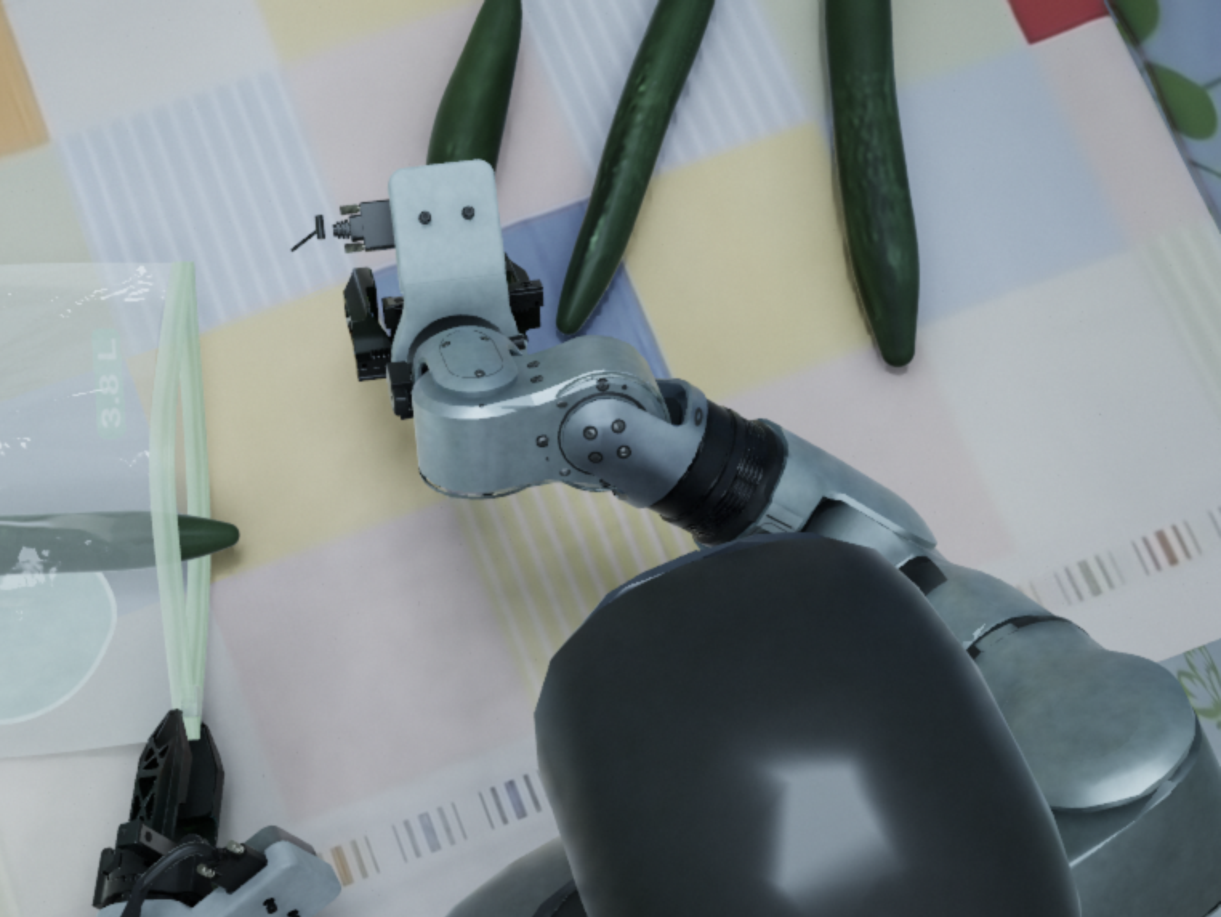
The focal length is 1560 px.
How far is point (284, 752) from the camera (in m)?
0.848
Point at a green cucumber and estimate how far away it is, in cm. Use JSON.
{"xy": [862, 36], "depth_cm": 90.9}
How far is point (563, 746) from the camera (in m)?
0.379
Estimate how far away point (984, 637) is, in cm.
60.0
